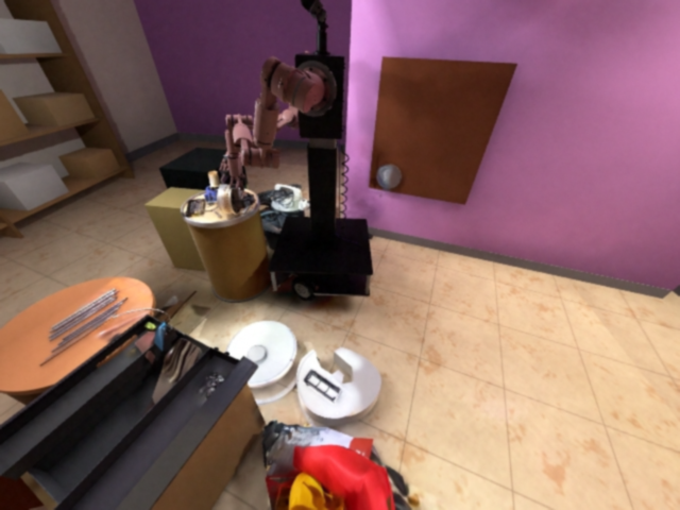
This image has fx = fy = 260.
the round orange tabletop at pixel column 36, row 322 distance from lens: 878 millimetres
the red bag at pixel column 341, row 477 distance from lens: 760 millimetres
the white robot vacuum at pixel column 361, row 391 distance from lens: 1147 millimetres
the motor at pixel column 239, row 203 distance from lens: 1275 millimetres
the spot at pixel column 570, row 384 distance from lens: 1293 millimetres
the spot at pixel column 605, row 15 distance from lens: 1152 millimetres
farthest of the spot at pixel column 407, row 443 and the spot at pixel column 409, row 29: the spot at pixel column 409, row 29
